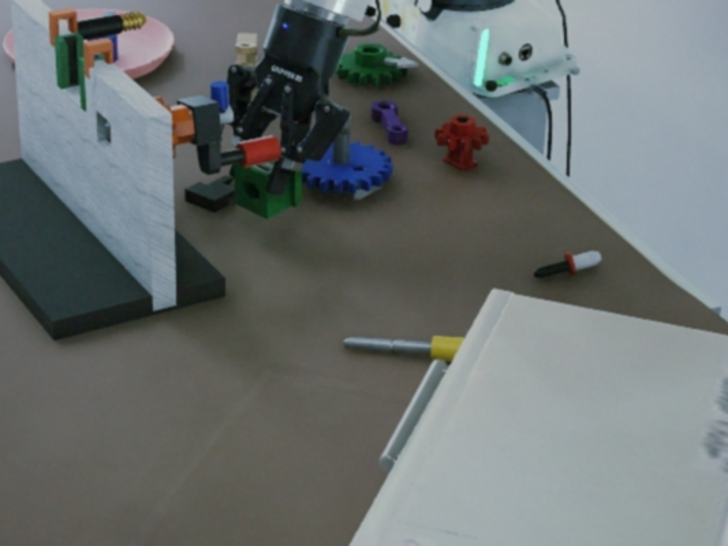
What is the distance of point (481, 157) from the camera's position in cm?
200.7

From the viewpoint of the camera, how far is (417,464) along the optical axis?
45.37 inches

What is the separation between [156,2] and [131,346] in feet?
2.749

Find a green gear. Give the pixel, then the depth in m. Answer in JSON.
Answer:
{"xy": [366, 56], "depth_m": 2.170}

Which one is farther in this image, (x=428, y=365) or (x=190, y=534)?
(x=428, y=365)

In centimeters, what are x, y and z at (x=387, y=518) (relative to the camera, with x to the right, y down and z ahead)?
(1.4, 14.5, 110.8)

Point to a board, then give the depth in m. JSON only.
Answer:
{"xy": [52, 208], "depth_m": 1.834}

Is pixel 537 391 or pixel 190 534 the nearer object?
pixel 537 391

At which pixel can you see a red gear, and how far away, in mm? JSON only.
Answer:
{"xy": [452, 134], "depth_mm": 1963}

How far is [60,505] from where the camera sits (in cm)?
144.5

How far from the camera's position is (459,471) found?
3.765ft

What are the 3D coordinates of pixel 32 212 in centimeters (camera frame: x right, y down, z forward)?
(-32.4, -5.9, 182.5)

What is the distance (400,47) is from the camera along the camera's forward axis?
2.272 meters

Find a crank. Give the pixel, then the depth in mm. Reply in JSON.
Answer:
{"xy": [250, 150], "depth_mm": 1709}

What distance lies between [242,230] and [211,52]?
45.5 cm

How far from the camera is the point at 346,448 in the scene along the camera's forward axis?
1.523m

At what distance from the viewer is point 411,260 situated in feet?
5.918

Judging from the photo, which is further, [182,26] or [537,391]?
[182,26]

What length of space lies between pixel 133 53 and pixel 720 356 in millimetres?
1132

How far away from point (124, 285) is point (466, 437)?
0.604 m

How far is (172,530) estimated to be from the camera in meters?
1.422
